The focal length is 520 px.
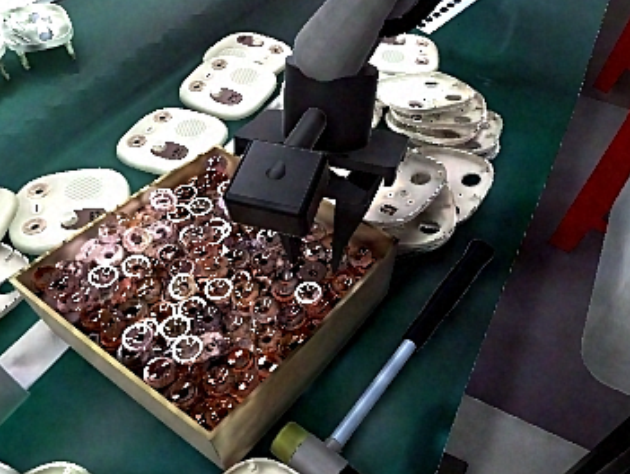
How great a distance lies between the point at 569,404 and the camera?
114.4 centimetres

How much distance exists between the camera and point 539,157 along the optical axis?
1.908 feet

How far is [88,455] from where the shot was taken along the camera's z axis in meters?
0.38

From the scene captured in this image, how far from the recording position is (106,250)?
417mm

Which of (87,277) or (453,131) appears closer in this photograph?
(87,277)

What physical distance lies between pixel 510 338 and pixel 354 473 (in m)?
1.04

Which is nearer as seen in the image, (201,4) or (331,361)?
(331,361)

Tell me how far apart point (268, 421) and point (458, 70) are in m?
0.54

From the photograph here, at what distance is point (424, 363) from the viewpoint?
1.362 feet

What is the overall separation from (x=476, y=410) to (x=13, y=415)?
78.6 cm

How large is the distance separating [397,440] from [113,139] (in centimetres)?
45.2

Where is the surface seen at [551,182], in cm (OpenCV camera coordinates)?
(79.1, -18.3, 163.6)

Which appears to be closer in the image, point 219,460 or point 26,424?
point 219,460

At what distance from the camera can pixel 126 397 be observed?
407 millimetres

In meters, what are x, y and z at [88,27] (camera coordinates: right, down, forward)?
(-0.310, -0.294, 0.776)

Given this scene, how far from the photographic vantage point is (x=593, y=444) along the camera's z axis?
1083 mm

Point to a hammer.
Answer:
(331,471)

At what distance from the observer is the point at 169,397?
0.34 metres
